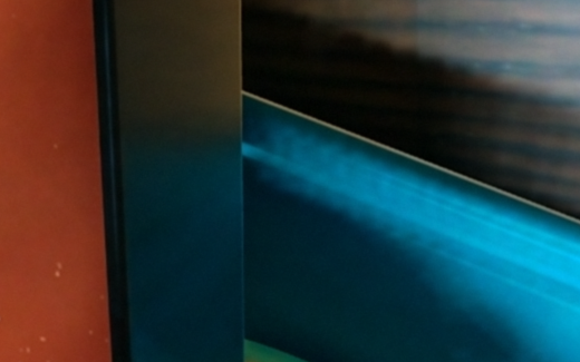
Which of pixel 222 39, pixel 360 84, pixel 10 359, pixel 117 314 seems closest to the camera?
pixel 117 314

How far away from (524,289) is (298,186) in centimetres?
4.0

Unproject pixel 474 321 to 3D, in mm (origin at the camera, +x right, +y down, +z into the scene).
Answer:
(30, 23, 169)

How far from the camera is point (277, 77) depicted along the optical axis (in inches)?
6.62

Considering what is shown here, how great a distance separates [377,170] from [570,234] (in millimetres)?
28

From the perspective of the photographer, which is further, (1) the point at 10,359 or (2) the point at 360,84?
(2) the point at 360,84

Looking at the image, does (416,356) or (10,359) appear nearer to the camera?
(10,359)

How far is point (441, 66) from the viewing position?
0.16m

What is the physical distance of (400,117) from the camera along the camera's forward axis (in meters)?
0.16

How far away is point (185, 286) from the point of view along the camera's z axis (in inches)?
3.52

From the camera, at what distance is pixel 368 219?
16.8 cm

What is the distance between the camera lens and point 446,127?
0.534 feet

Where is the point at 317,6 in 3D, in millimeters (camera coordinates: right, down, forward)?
(5, -29, 162)

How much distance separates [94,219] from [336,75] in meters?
0.06

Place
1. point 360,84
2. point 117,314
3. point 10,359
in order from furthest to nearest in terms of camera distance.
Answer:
point 360,84
point 10,359
point 117,314

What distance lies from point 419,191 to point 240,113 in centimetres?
4.5

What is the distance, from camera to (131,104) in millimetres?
71

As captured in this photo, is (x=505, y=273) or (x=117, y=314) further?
(x=505, y=273)

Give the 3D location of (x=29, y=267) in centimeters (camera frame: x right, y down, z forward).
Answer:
(-3.2, 1.1, 12.0)

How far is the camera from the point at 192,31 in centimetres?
8.7

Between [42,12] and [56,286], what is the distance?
34 millimetres

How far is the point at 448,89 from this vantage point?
0.526 feet
